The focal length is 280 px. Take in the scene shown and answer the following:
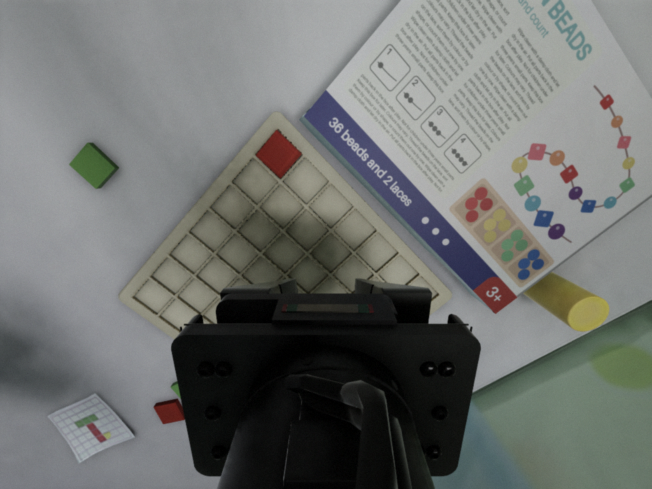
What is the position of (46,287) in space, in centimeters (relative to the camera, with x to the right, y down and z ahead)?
(-25.6, 3.9, 25.6)

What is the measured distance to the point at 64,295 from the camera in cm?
25.9

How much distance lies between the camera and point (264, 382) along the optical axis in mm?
86

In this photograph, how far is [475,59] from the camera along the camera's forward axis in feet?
0.565

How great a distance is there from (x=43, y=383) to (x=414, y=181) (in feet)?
1.353

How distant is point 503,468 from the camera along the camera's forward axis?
24.4 centimetres

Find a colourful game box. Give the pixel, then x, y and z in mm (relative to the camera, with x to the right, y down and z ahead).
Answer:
(470, 151), at (98, -63, 189)

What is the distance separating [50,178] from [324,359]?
0.910 feet

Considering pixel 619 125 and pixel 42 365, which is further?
pixel 42 365

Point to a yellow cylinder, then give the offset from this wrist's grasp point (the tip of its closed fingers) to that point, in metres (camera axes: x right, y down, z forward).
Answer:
(581, 305), offset (0.182, 0.013, 0.004)

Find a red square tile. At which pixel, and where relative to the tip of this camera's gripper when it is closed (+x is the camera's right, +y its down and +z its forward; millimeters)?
(274,151), offset (-39, -101, 16)

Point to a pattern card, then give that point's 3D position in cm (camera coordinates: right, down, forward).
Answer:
[86,426], at (-26.1, 19.8, 30.5)

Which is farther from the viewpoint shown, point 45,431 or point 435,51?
point 45,431

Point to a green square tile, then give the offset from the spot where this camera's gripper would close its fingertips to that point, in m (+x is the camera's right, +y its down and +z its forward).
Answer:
(95, 158), offset (-0.178, -0.096, 0.020)

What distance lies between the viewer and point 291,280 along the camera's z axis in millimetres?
166

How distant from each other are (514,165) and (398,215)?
0.274ft

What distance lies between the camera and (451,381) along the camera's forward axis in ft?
0.314

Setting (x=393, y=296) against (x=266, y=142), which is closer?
(x=393, y=296)

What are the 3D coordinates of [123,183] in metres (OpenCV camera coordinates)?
(-0.165, -0.050, 0.227)

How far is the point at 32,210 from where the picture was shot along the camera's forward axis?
0.234m

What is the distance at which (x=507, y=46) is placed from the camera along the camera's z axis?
0.558ft

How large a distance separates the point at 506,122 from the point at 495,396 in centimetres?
26.7
